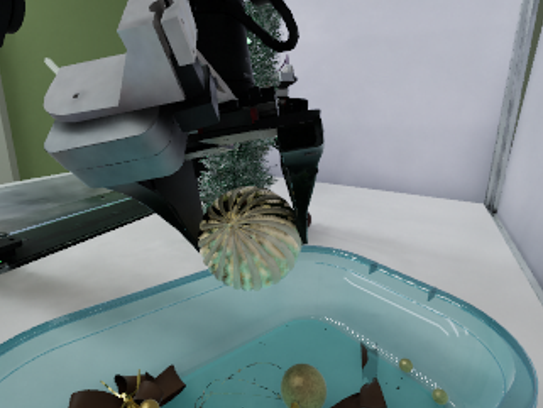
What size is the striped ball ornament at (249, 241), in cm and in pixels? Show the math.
Real size: about 7.4 cm
Edge pixels: (249, 186), (249, 291)
Size in the image = 291 - 186 = 105 px
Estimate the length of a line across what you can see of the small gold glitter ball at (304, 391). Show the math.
Real size: about 3.7 cm
Edge pixels: (280, 391), (326, 391)
Size in the image = 326 - 280 = 46 px
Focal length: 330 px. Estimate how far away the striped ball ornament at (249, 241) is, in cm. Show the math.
Depth = focal length * real size / size in the image = 330 * 7.4 / 105 = 23.3 cm
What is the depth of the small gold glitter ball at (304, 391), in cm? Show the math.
Depth = focal length * real size / size in the image = 330 * 3.7 / 46 = 26.5 cm
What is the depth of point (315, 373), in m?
0.271
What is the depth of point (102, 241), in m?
0.599
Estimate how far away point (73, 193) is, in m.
0.888
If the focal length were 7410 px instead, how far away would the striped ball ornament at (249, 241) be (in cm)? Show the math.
Depth = focal length * real size / size in the image = 7410 * 7.4 / 105 = 522.2 cm
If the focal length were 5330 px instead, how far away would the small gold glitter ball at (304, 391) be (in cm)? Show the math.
Depth = focal length * real size / size in the image = 5330 * 3.7 / 46 = 428.7 cm
